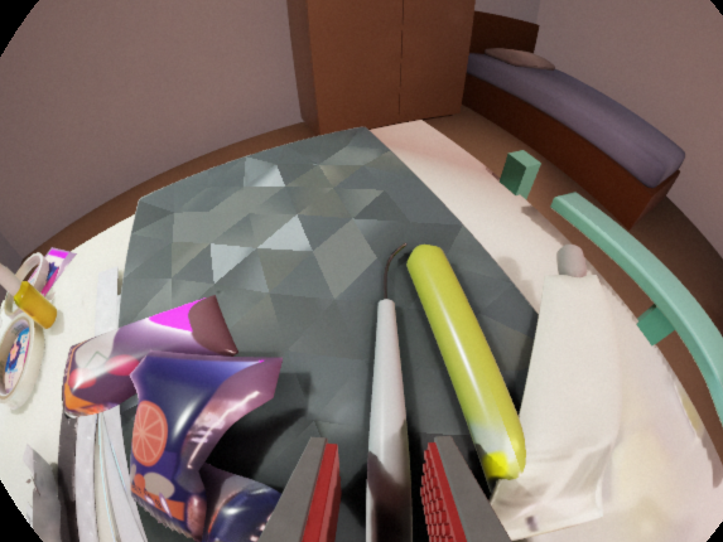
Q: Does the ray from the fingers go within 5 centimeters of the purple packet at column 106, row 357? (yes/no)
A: No
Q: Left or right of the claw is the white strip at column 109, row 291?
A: left
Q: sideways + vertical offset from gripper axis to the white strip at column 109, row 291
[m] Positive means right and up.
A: [-0.208, 0.036]
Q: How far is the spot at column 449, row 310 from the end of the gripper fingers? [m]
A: 0.062
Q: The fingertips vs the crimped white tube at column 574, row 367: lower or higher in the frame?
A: Lower
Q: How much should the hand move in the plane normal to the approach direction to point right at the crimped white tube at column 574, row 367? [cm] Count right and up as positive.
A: [7.4, 2.0]
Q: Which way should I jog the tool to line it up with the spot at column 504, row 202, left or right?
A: right
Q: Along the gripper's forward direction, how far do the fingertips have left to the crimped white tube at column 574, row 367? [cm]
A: 2.1
